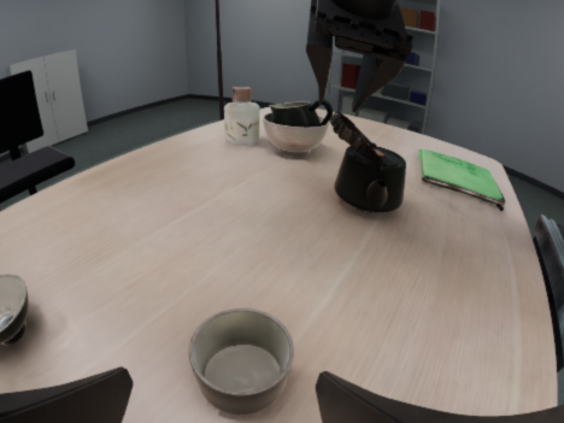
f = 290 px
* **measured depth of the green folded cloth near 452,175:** 454 millimeters.
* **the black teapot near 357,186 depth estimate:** 331 millimeters.
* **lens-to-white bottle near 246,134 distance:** 512 millimeters.
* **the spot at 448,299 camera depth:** 233 millimeters.
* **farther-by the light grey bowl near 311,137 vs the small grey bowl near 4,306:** 302 millimeters.
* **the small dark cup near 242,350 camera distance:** 174 millimeters.
